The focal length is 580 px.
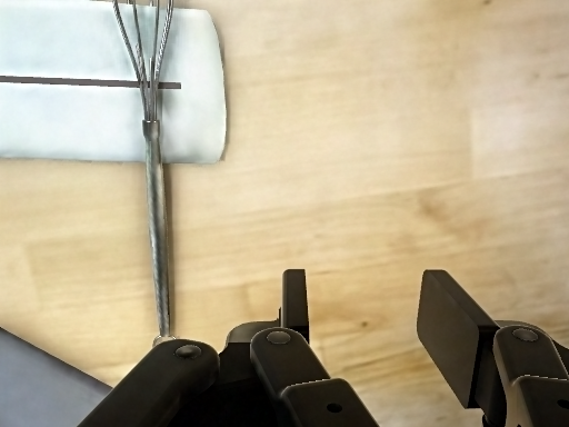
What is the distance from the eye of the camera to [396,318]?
0.919ft

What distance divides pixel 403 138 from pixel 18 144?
0.164m

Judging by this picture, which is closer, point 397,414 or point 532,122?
point 532,122

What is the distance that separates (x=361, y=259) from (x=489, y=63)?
0.335ft

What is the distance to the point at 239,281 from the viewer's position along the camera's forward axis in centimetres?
27.0

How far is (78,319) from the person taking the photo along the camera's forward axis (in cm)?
27.1

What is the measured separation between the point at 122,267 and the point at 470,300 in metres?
0.169

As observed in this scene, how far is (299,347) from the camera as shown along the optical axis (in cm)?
11.8

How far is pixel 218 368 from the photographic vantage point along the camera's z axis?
0.115m

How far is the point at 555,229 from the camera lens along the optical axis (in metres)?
0.272

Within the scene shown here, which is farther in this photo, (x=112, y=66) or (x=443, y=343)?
(x=112, y=66)

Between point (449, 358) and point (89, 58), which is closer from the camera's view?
point (449, 358)

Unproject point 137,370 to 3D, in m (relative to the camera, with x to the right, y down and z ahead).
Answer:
(-0.027, 0.029, 0.108)

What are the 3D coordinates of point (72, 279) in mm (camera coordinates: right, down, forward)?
(-96, 30, 265)

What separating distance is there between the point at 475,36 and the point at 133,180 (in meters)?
0.158

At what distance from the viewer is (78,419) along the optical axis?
0.814 feet

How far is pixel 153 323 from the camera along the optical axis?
27.4 centimetres
